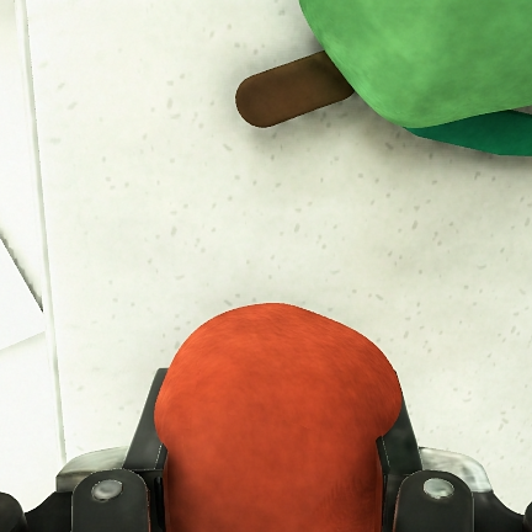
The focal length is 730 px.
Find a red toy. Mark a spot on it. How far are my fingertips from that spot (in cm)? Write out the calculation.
Where the fingertips would meet: at (275, 403), depth ≈ 16.4 cm
Red toy: at (276, 427), depth ≈ 12.7 cm
Forward = object depth − fingertip depth = 12.7 − 16.4 = -3.7 cm
Right of the fingertips ≈ 0.1 cm
Down from the fingertips ≈ -0.3 cm
Straight-line distance = √(forward² + right² + down²) = √((-3.7)² + 0.1² + (-0.3)²) = 3.7 cm
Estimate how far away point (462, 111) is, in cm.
14.4
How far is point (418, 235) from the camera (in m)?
0.197
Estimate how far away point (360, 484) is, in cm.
13.0
